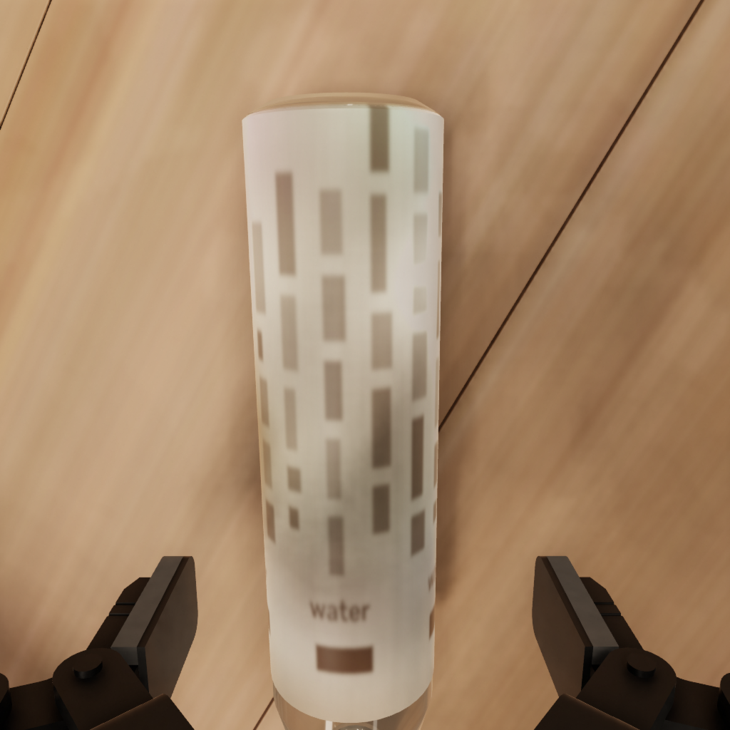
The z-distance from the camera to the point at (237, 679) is 9.1 in.
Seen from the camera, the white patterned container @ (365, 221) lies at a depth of 5.7 in.
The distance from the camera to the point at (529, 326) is 7.9 in.
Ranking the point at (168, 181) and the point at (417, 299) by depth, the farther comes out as the point at (168, 181).
